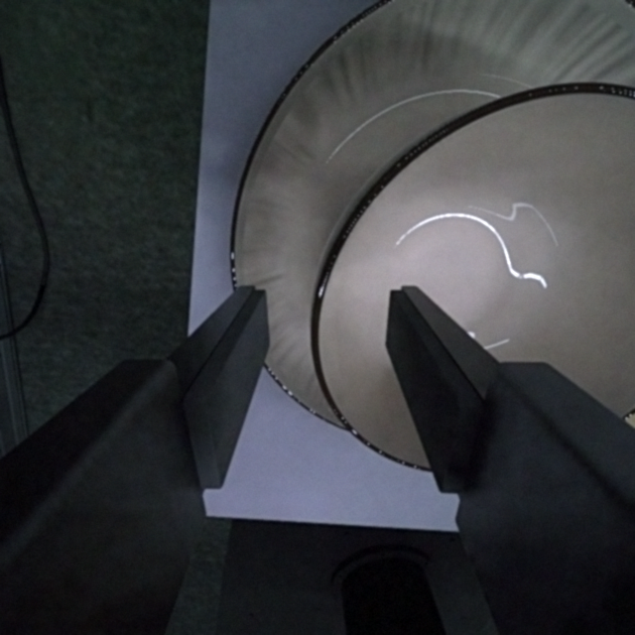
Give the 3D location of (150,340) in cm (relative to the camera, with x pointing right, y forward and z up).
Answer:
(-43.1, 81.5, -6.0)

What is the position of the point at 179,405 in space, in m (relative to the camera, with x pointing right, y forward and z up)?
(-0.018, 0.041, -0.011)

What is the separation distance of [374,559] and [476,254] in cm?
60.5

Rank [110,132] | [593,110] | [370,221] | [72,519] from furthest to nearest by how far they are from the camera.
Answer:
[110,132] > [370,221] > [593,110] > [72,519]

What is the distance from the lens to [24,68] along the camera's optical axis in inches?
22.94

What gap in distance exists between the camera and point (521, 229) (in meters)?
0.126

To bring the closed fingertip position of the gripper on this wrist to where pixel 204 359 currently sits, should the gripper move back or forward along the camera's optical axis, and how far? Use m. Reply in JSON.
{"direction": "back", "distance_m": 0.039}

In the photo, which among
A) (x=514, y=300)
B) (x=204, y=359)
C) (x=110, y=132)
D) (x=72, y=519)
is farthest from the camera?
(x=110, y=132)

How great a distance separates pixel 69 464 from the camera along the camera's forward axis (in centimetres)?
2.5

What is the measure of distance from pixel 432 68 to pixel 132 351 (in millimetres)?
900

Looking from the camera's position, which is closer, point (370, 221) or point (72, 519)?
point (72, 519)

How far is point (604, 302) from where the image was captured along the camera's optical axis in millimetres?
117

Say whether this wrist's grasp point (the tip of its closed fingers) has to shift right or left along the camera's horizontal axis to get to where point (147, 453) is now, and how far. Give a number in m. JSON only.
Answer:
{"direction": "left", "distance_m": 0.021}

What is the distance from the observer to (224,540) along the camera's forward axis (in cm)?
114.4

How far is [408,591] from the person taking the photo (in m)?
0.503

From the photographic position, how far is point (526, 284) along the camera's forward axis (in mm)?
135

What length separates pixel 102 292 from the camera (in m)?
0.756

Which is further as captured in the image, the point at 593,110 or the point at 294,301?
the point at 294,301

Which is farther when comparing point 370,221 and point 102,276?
point 102,276

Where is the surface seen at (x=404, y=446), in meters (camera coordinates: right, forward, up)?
(0.031, 0.112, -0.046)

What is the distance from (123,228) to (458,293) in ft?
2.537

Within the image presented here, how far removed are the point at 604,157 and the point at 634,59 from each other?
0.147ft

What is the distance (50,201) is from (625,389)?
91.9 centimetres

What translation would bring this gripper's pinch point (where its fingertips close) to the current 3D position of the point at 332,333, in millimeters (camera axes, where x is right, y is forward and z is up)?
(3, 25, -6)

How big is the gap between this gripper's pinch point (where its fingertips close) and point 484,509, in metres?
0.058

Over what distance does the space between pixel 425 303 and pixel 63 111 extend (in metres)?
0.846

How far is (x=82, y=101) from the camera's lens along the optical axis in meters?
0.609
